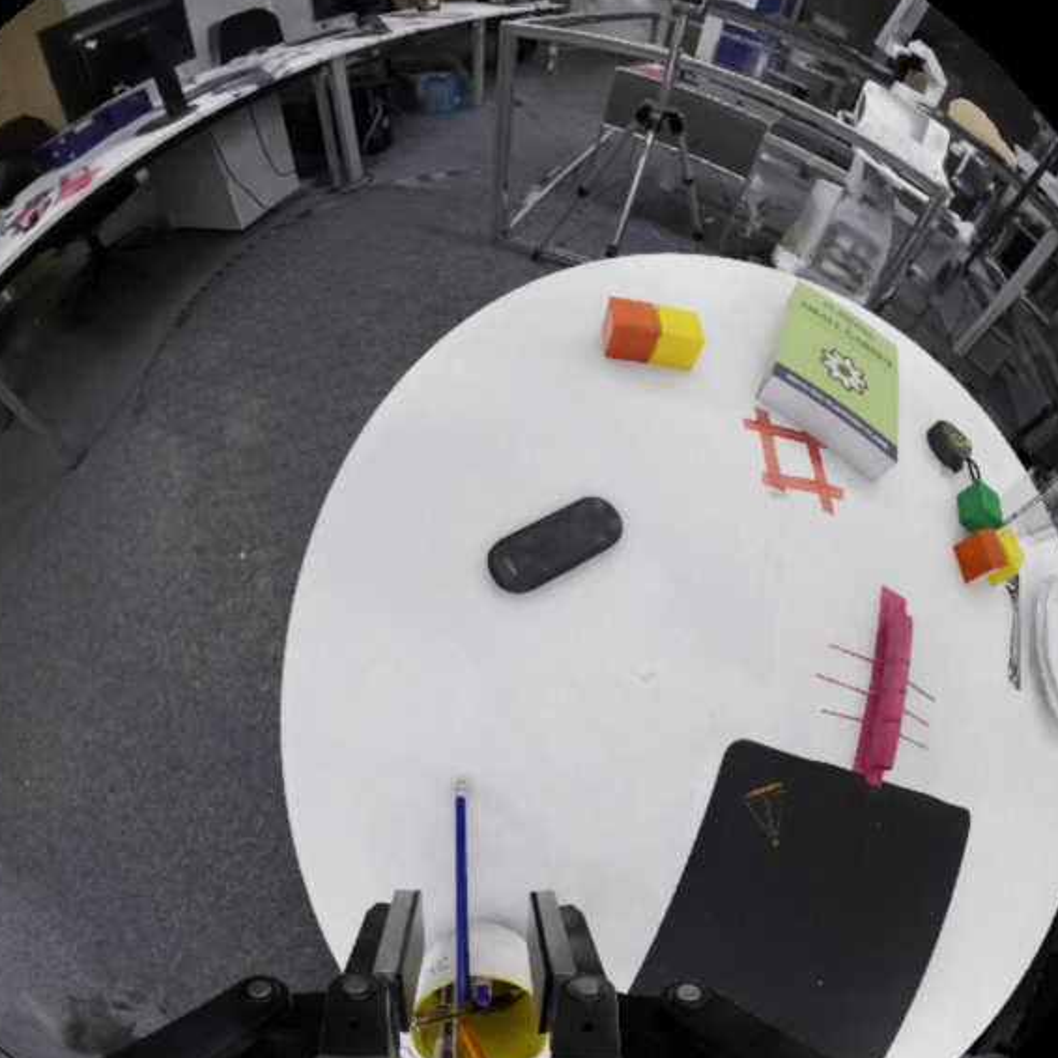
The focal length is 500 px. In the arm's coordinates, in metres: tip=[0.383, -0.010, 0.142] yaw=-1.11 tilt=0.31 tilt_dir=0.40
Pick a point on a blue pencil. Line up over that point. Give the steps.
Blue pencil: at (464, 948)
Where the gripper would land: (471, 814)
Gap right in the picture ≈ -0.004 m
Gap up in the picture ≈ -0.069 m
Picture right, in the arm's axes = (cos(yaw), sin(yaw)) = (cos(-1.11), sin(-1.11)) = (0.445, -0.896)
Picture up, in the arm's axes = (-sin(yaw), cos(yaw)) = (0.896, 0.445)
Move = gap right × picture right + gap up × picture up = -0.004 × (0.445, -0.896) + (-0.069) × (0.896, 0.445) = (-0.064, -0.027) m
New position = tip + move = (0.383, -0.010) + (-0.064, -0.027) = (0.319, -0.037) m
Distance to move = √((-0.064)² + (-0.027)²) = 0.069 m
Already lined up (within 0.02 m)? 0.069 ≥ 0.02, so no
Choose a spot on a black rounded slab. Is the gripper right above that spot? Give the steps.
Black rounded slab: at (556, 554)
Where the gripper would land: (471, 814)
Gap right in the picture ≈ 0.066 m
Gap up in the picture ≈ 0.201 m
Picture right, in the arm's axes = (cos(yaw), sin(yaw)) = (cos(-1.11), sin(-1.11)) = (0.445, -0.896)
Picture up, in the arm's axes = (-sin(yaw), cos(yaw)) = (0.896, 0.445)
Move = gap right × picture right + gap up × picture up = 0.066 × (0.445, -0.896) + 0.201 × (0.896, 0.445) = (0.209, 0.030) m
New position = tip + move = (0.383, -0.010) + (0.209, 0.030) = (0.592, 0.020) m
Distance to move = √(0.209² + 0.030²) = 0.211 m
Lined up (within 0.02 m)? 0.211 ≥ 0.02, so no
